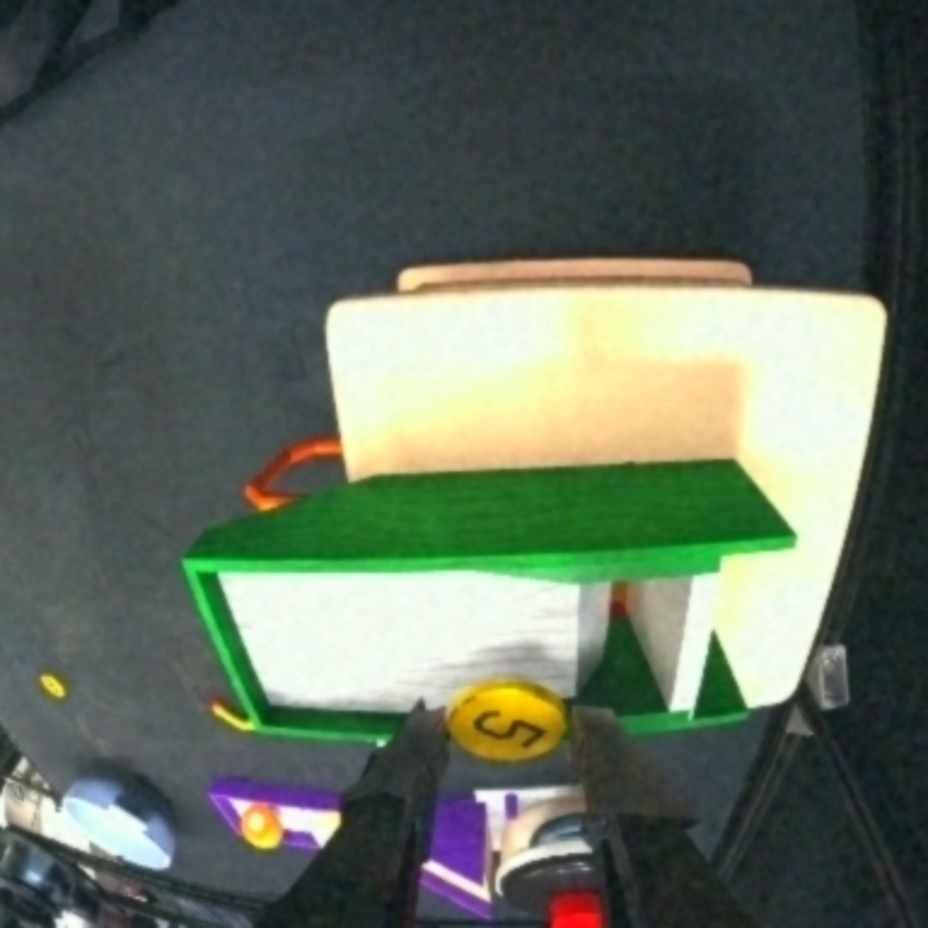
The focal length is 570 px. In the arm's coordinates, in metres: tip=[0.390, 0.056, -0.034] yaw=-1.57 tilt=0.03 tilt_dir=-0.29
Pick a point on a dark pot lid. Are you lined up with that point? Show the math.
Dark pot lid: pixel (576, 868)
Going straight down, the gripper lands at: (507, 651)
Gap right in the picture: about 0.044 m
Gap up in the picture: about -0.280 m
Picture right, in the arm's axes = (cos(yaw), sin(yaw)) = (cos(-1.57), sin(-1.57)) = (0.001, -1.000)
Picture up, in the arm's axes = (-sin(yaw), cos(yaw)) = (1.000, 0.001)
Move = gap right * picture right + gap up * picture up = 0.044 * (0.001, -1.000) + (-0.280) * (1.000, 0.001) = (-0.280, -0.044) m
Goal = tip + move = (0.390, 0.056) + (-0.280, -0.044) = (0.110, 0.012) m
Length of the move = sqrt((-0.280)^2 + (-0.044)^2) = 0.283 m
Lined up (within 0.02 m)? 0.283 >= 0.02, so no
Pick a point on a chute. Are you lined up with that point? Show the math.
Chute: pixel (298, 634)
Going straight down, the gripper lands at: (507, 651)
Gap right in the picture: about -0.052 m
Gap up in the picture: about 0.003 m
Picture right, in the arm's axes = (cos(yaw), sin(yaw)) = (cos(-1.57), sin(-1.57)) = (0.001, -1.000)
Picture up, in the arm's axes = (-sin(yaw), cos(yaw)) = (1.000, 0.001)
Move = gap right * picture right + gap up * picture up = -0.052 * (0.001, -1.000) + 0.003 * (1.000, 0.001) = (0.003, 0.052) m
Goal = tip + move = (0.390, 0.056) + (0.003, 0.052) = (0.393, 0.108) m
Length of the move = sqrt(0.003^2 + 0.052^2) = 0.052 m
Lined up (within 0.02 m)? 0.052 >= 0.02, so no
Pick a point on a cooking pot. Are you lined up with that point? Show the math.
Cooking pot: pixel (535, 842)
Going straight down, the gripper lands at: (507, 651)
Gap right in the picture: about 0.017 m
Gap up in the picture: about -0.280 m
Picture right, in the arm's axes = (cos(yaw), sin(yaw)) = (cos(-1.57), sin(-1.57)) = (0.001, -1.000)
Picture up, in the arm's axes = (-sin(yaw), cos(yaw)) = (1.000, 0.001)
Move = gap right * picture right + gap up * picture up = 0.017 * (0.001, -1.000) + (-0.280) * (1.000, 0.001) = (-0.280, -0.017) m
Goal = tip + move = (0.390, 0.056) + (-0.280, -0.017) = (0.110, 0.039) m
Length of the move = sqrt((-0.280)^2 + (-0.017)^2) = 0.281 m
Lined up (within 0.02 m)? 0.281 >= 0.02, so no
